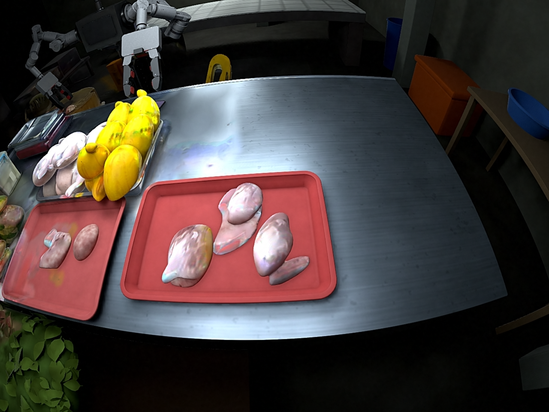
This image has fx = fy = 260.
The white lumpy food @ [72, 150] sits 76.7cm from the camera.
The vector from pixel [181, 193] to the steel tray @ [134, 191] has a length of 17.4cm.
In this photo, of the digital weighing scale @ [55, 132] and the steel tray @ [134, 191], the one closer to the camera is the steel tray.
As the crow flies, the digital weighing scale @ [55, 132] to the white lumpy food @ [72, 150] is 61.1cm.
